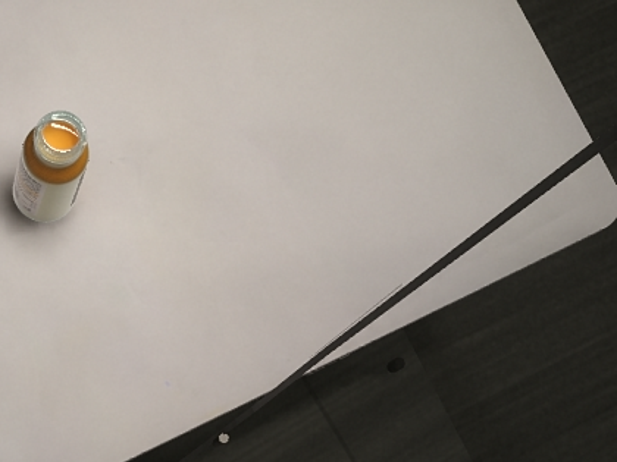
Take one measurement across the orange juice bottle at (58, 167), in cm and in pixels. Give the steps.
Real size ≈ 5.3 cm
Edge pixels: (20, 155), (83, 176)
Size in the image = sqrt((83 - 20)^2 + (176 - 155)^2) = 66 px
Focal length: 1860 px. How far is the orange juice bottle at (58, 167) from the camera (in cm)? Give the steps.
Depth = focal length * real size / size in the image = 1860 * 5.3 / 66 = 149.4 cm
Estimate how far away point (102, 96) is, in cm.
161.7
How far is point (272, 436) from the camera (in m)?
2.332
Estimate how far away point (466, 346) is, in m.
2.388
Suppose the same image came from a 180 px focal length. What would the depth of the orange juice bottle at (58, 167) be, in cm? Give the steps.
Depth = focal length * real size / size in the image = 180 * 5.3 / 66 = 14.5 cm
